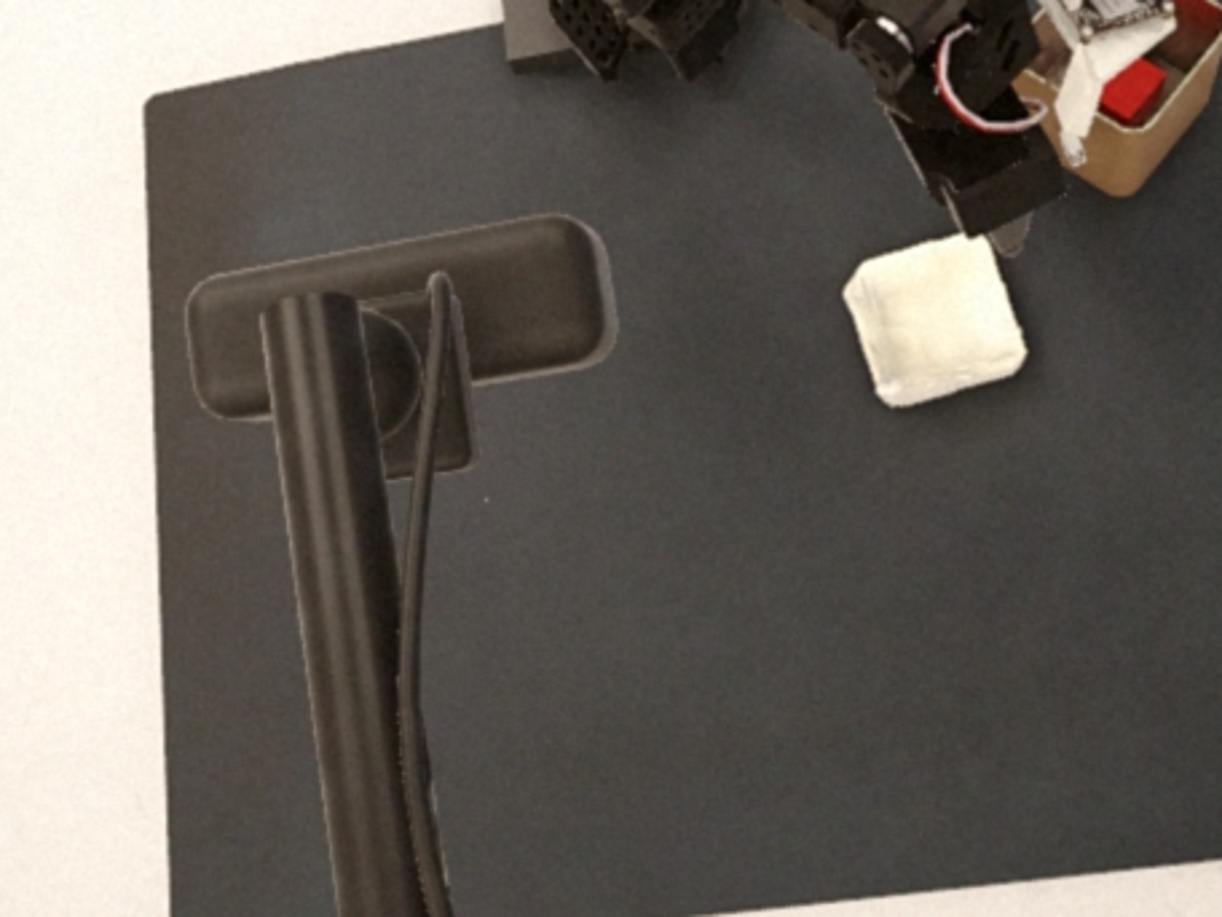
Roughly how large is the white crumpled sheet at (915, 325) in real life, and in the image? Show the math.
True size ≈ 7.2 cm
Endpoints: (863, 343), (1004, 296)
Size in pixels = √((1004 − 863)² + (343 − 296)²) = 149 px
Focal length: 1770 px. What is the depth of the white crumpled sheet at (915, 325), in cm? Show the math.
Depth = focal length × true size / size in pixels = 1770 × 7.2 / 149 = 85.5 cm
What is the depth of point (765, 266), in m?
0.913
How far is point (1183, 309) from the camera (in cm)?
85.5
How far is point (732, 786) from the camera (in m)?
0.837
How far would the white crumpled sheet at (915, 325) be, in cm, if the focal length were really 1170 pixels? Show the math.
Depth = focal length × true size / size in pixels = 1170 × 7.2 / 149 = 56.5 cm
